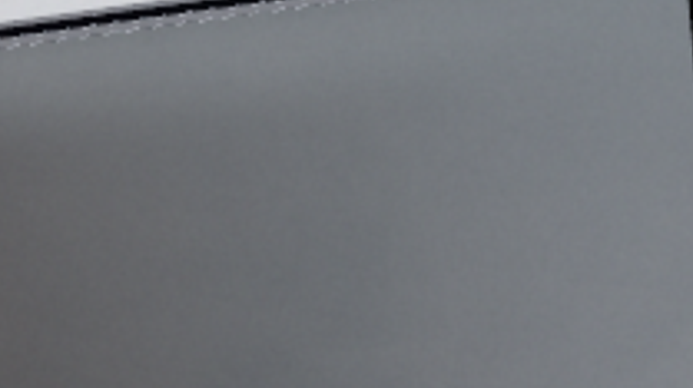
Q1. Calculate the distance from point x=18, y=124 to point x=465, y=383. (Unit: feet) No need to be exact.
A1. 1

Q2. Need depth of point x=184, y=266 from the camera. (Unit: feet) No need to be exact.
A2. 6

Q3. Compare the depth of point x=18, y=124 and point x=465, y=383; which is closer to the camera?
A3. point x=18, y=124

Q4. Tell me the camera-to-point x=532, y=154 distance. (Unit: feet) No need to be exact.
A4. 6

